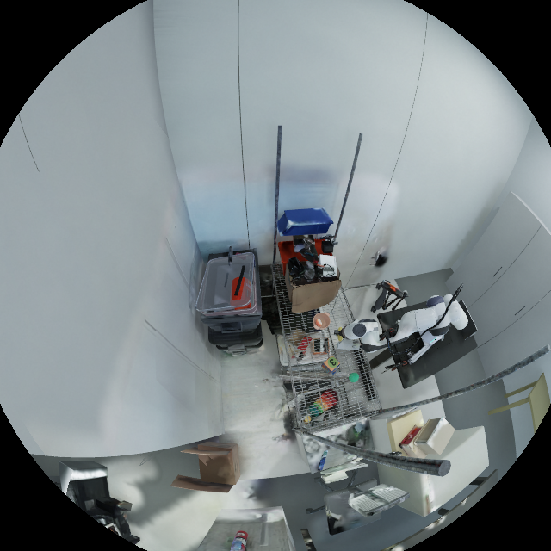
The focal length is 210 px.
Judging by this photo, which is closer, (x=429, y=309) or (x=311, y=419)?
(x=429, y=309)

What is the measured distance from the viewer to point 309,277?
1.374 m

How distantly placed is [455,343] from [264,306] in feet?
5.758

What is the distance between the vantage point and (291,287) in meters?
1.422

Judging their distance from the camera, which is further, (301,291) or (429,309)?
(301,291)

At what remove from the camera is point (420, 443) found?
673mm

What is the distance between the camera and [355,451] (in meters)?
0.331

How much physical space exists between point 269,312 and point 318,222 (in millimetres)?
905

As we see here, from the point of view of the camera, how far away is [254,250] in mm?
1681

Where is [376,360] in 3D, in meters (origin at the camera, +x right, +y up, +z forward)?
(0.883, -0.740, 1.579)

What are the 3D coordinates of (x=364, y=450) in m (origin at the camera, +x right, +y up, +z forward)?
(0.189, -0.372, 0.305)

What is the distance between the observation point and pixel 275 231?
1484 millimetres

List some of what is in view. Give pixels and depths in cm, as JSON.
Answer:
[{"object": "blue bin", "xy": [315, 223], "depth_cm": 134.1}, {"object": "cardboard box", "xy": [317, 297], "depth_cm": 144.8}]

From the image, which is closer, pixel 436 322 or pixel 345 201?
pixel 436 322

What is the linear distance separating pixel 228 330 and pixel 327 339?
881 mm

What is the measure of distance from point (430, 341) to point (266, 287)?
1583 millimetres

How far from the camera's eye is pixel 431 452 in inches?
23.99

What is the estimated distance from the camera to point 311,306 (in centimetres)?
147.4
